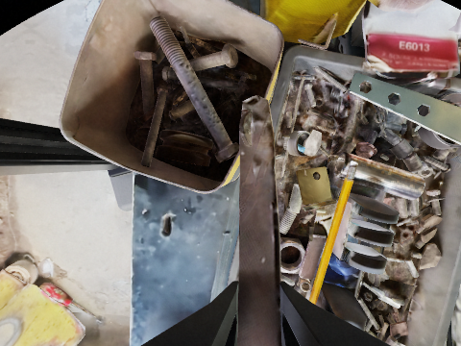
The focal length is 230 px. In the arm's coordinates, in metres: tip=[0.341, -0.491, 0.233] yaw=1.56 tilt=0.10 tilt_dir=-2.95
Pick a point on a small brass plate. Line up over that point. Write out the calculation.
Small brass plate: pixel (307, 183)
Going straight down, the gripper lands at: (257, 218)
Error right in the picture ≈ 0.053 m
Error up in the picture ≈ 0.043 m
Picture right, in the arm's axes = (cos(yaw), sin(yaw)) = (cos(1.56), sin(1.56)) = (0.011, 1.000)
Picture up, in the arm's axes = (-sin(yaw), cos(yaw)) = (-1.000, 0.011)
Move = error right · picture right + error up · picture up = 0.053 · (0.011, 1.000) + 0.043 · (-1.000, 0.011) = (-0.042, 0.053) m
Target = tip + move = (0.341, -0.491) + (-0.042, 0.053) = (0.299, -0.438) m
Length of the move = √((-0.042)² + 0.053²) = 0.068 m
Lined up to begin with (within 0.02 m)? 0.068 ≥ 0.02, so no
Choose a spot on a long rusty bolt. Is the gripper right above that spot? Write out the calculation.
Long rusty bolt: pixel (205, 114)
Going straight down, the gripper lands at: (257, 218)
Error right in the picture ≈ -0.048 m
Error up in the picture ≈ 0.108 m
Picture right, in the arm's axes = (cos(yaw), sin(yaw)) = (cos(1.56), sin(1.56)) = (0.011, 1.000)
Picture up, in the arm's axes = (-sin(yaw), cos(yaw)) = (-1.000, 0.011)
Move = error right · picture right + error up · picture up = -0.048 · (0.011, 1.000) + 0.108 · (-1.000, 0.011) = (-0.109, -0.047) m
Target = tip + move = (0.341, -0.491) + (-0.109, -0.047) = (0.232, -0.538) m
Length of the move = √((-0.109)² + (-0.047)²) = 0.119 m
Lined up (within 0.02 m)? 0.119 ≥ 0.02, so no
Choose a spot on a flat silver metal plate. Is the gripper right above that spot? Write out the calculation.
Flat silver metal plate: pixel (445, 121)
Going straight down, the gripper lands at: (257, 218)
Error right in the picture ≈ 0.180 m
Error up in the picture ≈ 0.103 m
Picture right, in the arm's axes = (cos(yaw), sin(yaw)) = (cos(1.56), sin(1.56)) = (0.011, 1.000)
Picture up, in the arm's axes = (-sin(yaw), cos(yaw)) = (-1.000, 0.011)
Move = error right · picture right + error up · picture up = 0.180 · (0.011, 1.000) + 0.103 · (-1.000, 0.011) = (-0.101, 0.181) m
Target = tip + move = (0.341, -0.491) + (-0.101, 0.181) = (0.240, -0.310) m
Length of the move = √((-0.101)² + 0.181²) = 0.207 m
Lined up (within 0.02 m)? 0.207 ≥ 0.02, so no
